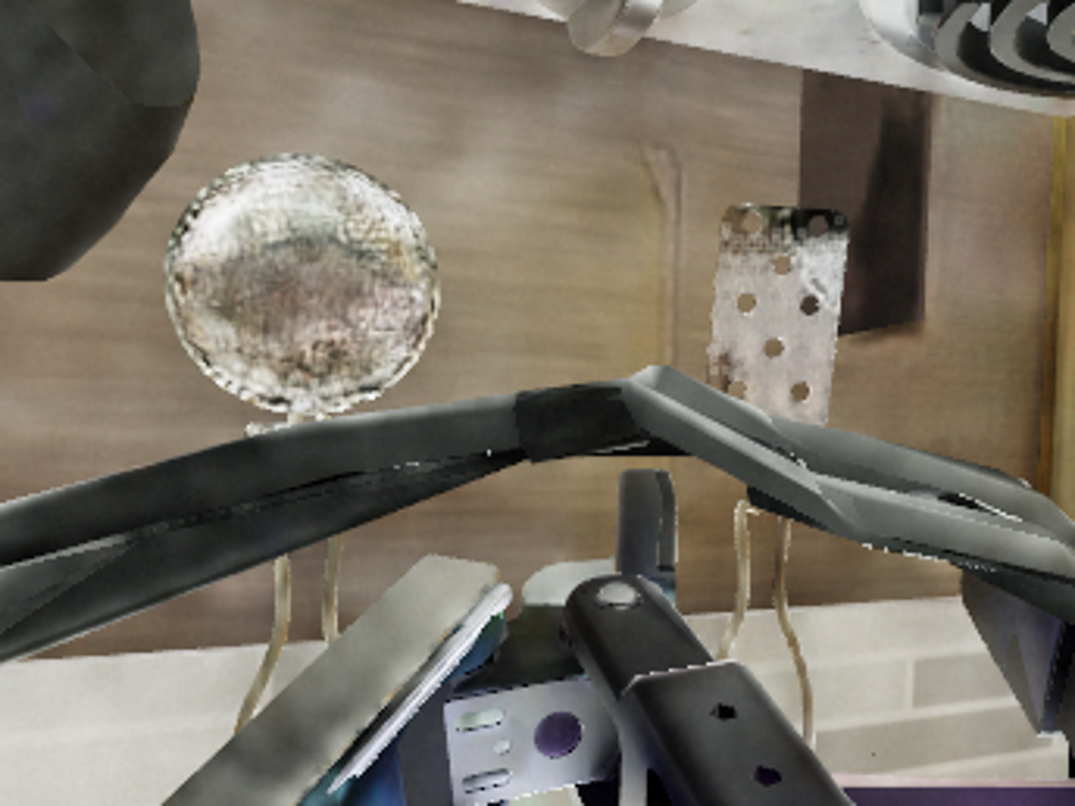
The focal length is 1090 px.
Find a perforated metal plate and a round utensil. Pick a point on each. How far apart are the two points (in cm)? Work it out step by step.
Perforated metal plate: at (770, 313), depth ≈ 22.6 cm
Round utensil: at (332, 245), depth ≈ 18.8 cm
Gap across the image ≈ 8.1 cm
Depth gap = 22.6 - 18.8 = 3.8 cm
Total distance = √(gap across the image² + depth gap²) = √(8.1² + 3.8²) = 8.9 cm
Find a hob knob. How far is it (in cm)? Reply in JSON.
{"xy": [604, 17], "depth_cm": 21.5}
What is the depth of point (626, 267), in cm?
27.9
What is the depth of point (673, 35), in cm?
27.6
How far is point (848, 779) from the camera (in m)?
0.100
